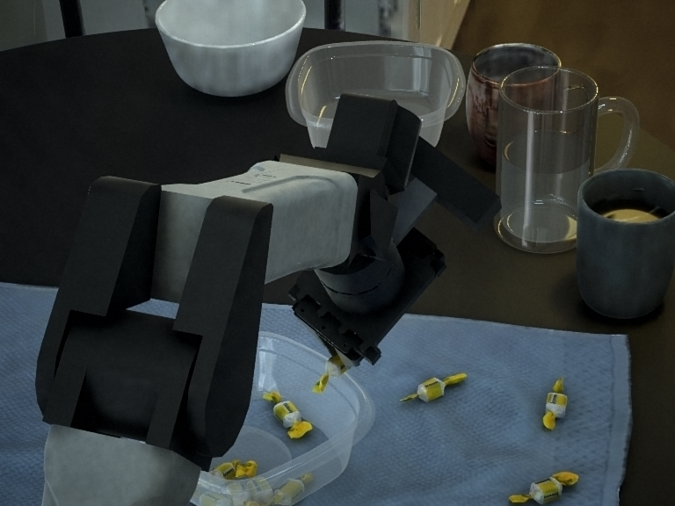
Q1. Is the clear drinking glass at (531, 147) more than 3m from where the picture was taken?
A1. No

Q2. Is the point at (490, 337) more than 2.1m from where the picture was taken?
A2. No

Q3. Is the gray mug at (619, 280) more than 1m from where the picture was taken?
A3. Yes

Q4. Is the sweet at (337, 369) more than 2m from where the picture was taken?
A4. No

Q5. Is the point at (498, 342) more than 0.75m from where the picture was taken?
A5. Yes

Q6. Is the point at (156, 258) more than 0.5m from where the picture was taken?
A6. Yes

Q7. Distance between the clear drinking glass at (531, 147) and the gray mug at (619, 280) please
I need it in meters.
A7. 0.15

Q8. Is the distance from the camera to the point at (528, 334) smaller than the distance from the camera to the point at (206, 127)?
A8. Yes

